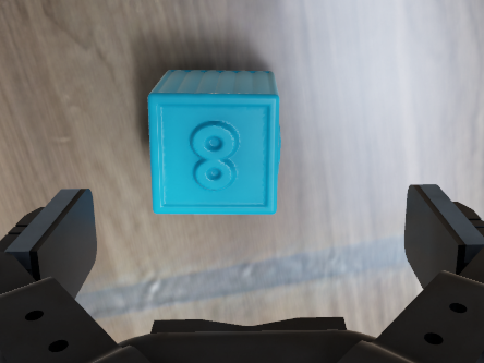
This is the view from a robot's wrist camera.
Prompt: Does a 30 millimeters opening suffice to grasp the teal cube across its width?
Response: no

